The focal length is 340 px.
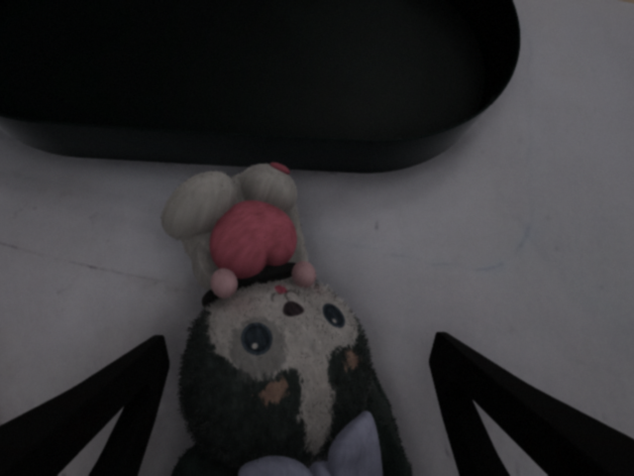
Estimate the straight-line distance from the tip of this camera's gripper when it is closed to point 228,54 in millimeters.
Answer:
169

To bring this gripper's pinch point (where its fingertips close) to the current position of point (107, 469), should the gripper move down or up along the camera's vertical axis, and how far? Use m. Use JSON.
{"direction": "down", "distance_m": 0.023}

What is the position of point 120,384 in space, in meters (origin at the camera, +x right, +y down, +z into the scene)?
(-0.049, 0.036, 0.081)

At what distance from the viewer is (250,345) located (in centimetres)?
9.4

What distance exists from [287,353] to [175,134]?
0.345ft

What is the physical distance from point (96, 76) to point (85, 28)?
0.037m

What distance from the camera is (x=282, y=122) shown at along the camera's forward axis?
180mm

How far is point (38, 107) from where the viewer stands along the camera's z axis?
0.173 meters

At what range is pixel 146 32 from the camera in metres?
0.193

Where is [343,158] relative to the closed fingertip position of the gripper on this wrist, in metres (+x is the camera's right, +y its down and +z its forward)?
(0.018, -0.074, 0.048)

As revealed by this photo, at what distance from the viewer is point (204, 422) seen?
9.2 centimetres

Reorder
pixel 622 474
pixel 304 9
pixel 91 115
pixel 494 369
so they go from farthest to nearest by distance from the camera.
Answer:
pixel 304 9 → pixel 91 115 → pixel 494 369 → pixel 622 474

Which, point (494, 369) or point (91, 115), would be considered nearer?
point (494, 369)

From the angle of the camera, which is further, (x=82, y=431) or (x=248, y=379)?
(x=248, y=379)

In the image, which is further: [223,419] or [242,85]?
[242,85]

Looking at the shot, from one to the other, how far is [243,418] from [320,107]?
155 millimetres

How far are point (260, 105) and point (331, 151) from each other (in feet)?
0.188

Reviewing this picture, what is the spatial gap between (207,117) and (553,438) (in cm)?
18.4

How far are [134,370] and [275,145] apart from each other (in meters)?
0.104

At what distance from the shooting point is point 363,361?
0.364ft

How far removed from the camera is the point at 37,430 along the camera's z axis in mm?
60

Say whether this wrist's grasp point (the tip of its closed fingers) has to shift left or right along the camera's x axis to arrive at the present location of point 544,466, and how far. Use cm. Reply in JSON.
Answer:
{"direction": "right", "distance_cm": 4.9}

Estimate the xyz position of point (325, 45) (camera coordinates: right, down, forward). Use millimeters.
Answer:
(4, -113, 199)

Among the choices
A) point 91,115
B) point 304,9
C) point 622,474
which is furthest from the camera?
point 304,9

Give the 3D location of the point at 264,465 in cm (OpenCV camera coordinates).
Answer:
(-1.4, 6.1, 8.9)

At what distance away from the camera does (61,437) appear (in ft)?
0.204

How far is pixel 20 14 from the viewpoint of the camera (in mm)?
191
